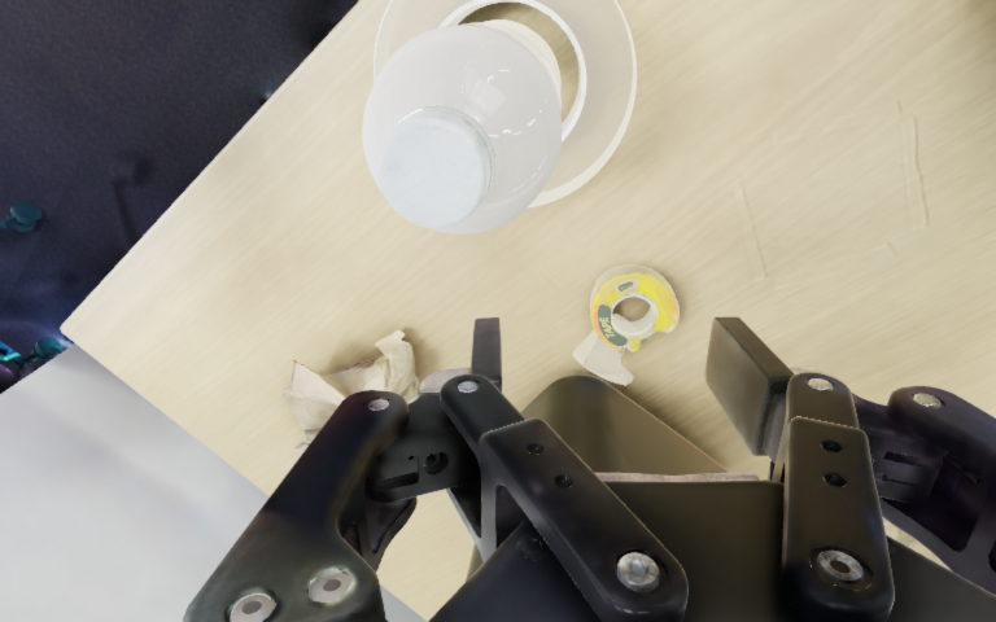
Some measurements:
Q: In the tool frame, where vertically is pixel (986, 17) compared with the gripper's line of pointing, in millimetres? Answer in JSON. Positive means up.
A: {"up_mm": 98}
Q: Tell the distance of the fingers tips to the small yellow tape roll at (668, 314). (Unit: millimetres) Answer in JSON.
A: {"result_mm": 188}
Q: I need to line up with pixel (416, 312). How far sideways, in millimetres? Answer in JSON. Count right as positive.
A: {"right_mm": -87}
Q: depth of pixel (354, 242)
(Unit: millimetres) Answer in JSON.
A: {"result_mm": 359}
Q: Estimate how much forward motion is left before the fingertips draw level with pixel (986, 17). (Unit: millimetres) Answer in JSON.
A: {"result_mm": 153}
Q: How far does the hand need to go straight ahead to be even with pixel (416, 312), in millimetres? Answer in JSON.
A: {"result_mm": 193}
